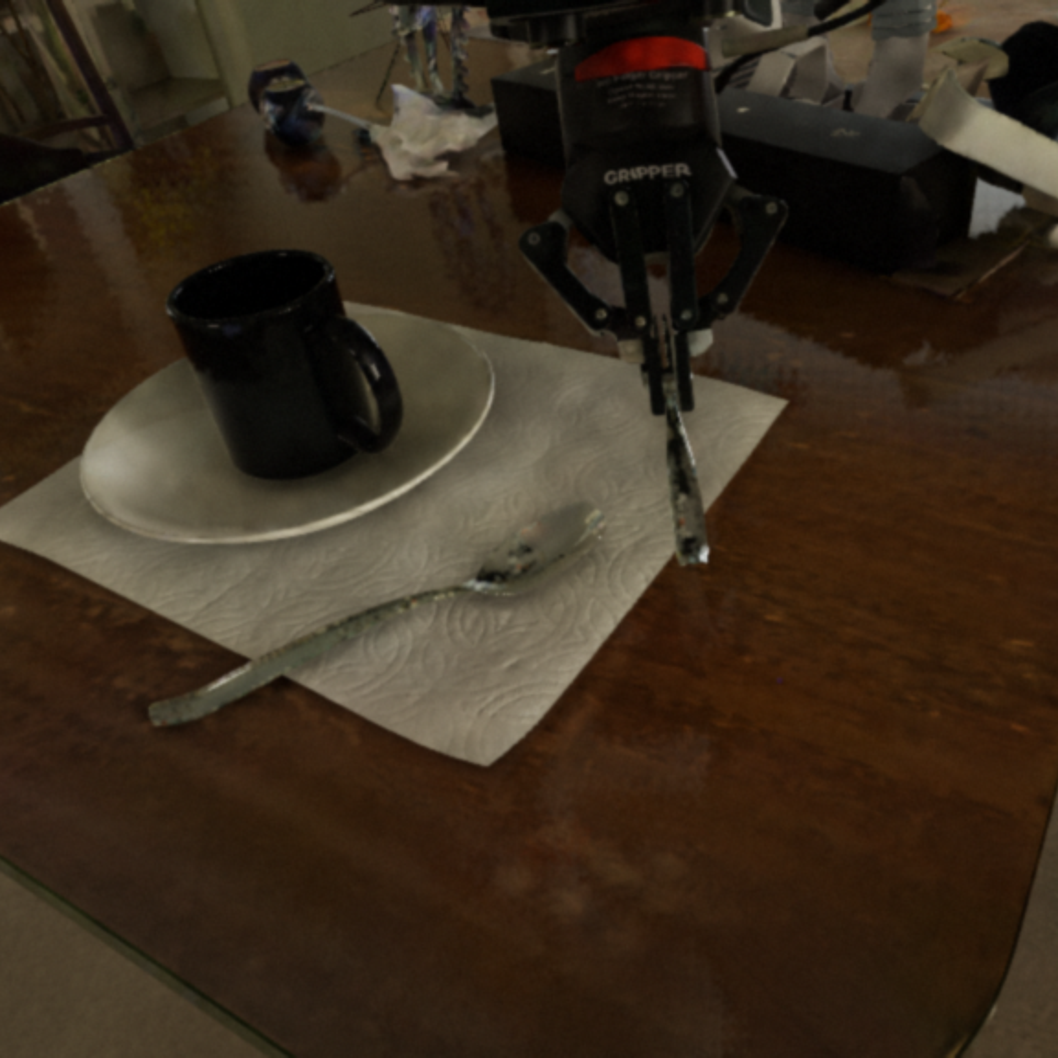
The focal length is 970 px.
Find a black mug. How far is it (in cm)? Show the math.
Pixel: (259, 401)
Endpoints: (242, 253), (334, 468)
Size in pixels = sqrt((334 - 242)^2 + (468 - 253)^2) = 234 px
Real size: about 12.3 cm
Depth = focal length * real size / size in pixels = 970 * 12.3 / 234 = 51.0 cm
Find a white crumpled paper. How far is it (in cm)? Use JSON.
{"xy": [405, 149], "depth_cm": 88.7}
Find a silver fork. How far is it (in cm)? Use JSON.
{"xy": [686, 540], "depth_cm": 41.7}
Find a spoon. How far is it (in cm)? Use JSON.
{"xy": [511, 564], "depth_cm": 44.8}
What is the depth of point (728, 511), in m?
0.47
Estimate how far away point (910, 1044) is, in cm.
27.7
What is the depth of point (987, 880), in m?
0.31
